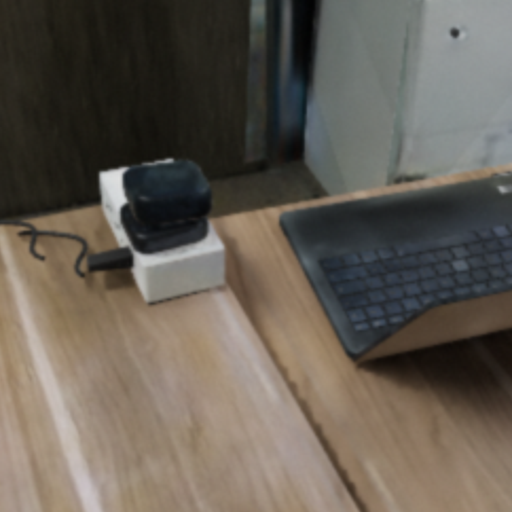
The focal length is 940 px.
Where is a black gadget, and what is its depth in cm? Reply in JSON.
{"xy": [136, 233], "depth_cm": 77.1}
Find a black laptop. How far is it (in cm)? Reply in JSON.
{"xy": [500, 259], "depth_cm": 95.6}
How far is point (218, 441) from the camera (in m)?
0.715
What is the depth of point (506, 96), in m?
2.046
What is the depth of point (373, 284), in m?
0.914
